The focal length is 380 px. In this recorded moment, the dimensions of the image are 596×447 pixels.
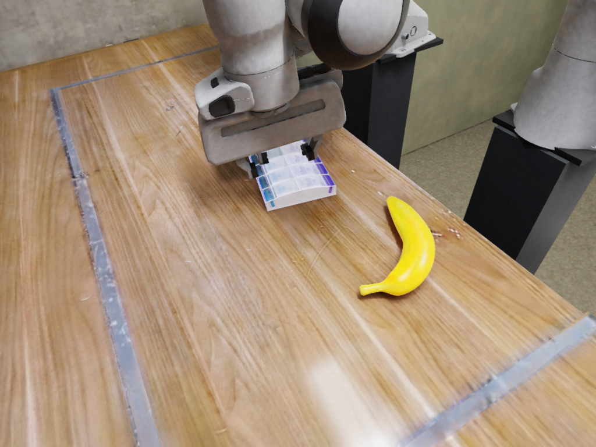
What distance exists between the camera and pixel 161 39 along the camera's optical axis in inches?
44.97

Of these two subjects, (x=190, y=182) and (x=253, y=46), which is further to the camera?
(x=190, y=182)

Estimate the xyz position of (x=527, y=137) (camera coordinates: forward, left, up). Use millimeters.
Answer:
(660, -394, 149)

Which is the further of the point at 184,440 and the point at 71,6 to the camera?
the point at 71,6

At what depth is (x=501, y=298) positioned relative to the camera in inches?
17.70

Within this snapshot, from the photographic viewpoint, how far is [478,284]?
0.47 m

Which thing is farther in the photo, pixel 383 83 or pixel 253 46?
pixel 383 83

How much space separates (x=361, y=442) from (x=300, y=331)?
127 millimetres

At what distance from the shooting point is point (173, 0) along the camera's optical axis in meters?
1.15

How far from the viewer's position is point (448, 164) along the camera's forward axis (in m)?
2.04

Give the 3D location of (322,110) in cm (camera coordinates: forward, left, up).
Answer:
(51.2, -3.2, 15.1)

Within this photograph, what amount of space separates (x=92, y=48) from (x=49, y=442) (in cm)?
110.1

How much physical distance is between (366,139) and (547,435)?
86.1 cm

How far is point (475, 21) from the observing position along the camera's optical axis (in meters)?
1.79

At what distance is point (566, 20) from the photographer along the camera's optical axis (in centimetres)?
56.1

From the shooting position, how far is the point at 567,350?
0.40m

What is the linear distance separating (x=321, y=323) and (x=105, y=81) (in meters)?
0.86
